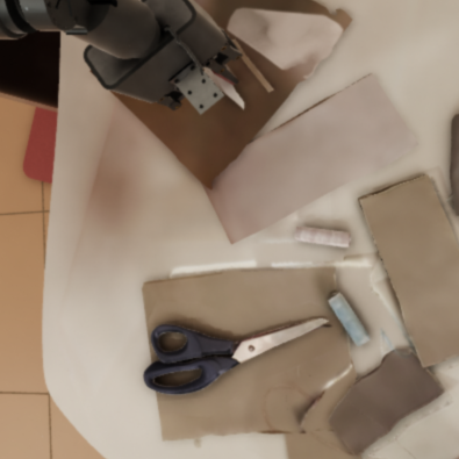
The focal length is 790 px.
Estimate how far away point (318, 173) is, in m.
0.815
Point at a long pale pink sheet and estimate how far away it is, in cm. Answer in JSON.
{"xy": [265, 183], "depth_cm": 83.4}
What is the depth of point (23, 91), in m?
1.185
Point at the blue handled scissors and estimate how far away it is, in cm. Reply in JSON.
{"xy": [201, 343], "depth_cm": 82.8}
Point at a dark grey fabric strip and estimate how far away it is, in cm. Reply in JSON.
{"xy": [368, 396], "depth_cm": 77.0}
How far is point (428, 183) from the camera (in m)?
0.771
